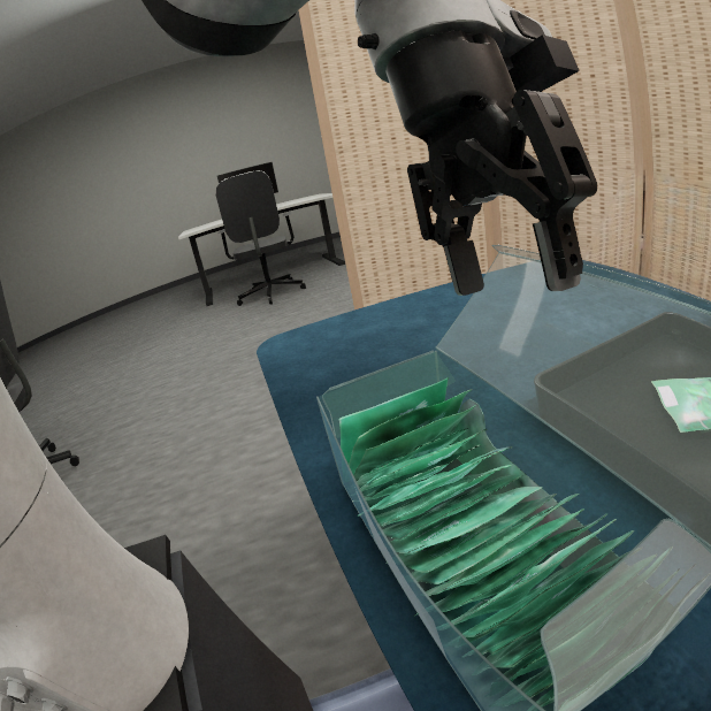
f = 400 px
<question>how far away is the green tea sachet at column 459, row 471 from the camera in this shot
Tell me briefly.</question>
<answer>About 22.3 cm.</answer>
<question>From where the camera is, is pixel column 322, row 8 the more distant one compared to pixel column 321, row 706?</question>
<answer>Yes</answer>
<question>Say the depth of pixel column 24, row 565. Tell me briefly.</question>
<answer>Estimated at 12.2 cm.</answer>
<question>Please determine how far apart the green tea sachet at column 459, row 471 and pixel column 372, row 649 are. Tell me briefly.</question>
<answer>Approximately 83.7 cm.</answer>
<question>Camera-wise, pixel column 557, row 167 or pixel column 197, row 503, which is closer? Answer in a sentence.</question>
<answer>Pixel column 557, row 167 sits closer.</answer>
